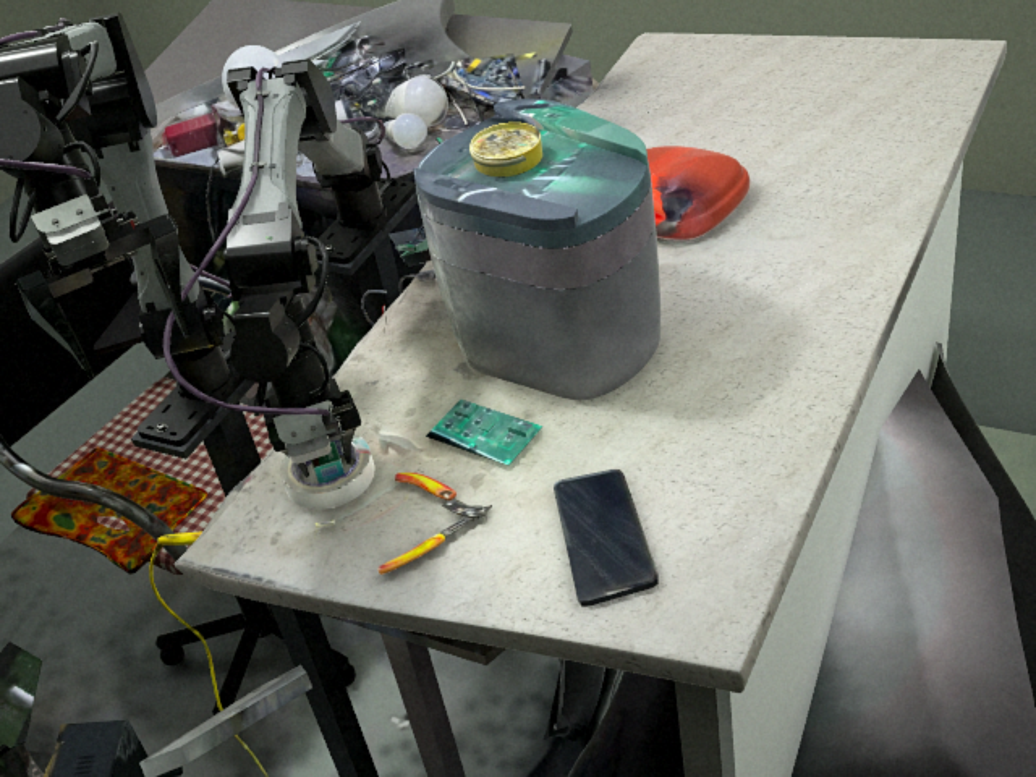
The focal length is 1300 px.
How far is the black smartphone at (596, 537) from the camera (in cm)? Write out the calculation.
Physical span ≈ 8.2 cm
Endpoints: (565, 545), (642, 526)
Apparent span = √((642 - 565)² + (545 - 526)²) = 79 px
Distance from the camera = focal length · physical span / apparent span = 1300 · 8.2 / 79 = 134.9 cm
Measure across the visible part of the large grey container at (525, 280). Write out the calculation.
Physical span ≈ 34.1 cm
Endpoints: (514, 100), (532, 388)
Apparent span = √((532 - 514)² + (388 - 100)²) = 289 px
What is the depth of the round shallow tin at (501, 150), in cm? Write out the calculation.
Physical span ≈ 8.3 cm
Endpoints: (469, 150), (542, 150)
Apparent span = 542 - 469 = 73 px
Distance from the camera = focal length · physical span / apparent span = 1300 · 8.3 / 73 = 147.8 cm
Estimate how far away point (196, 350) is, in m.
1.538
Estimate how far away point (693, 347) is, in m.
1.551
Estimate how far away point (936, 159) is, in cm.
178.7
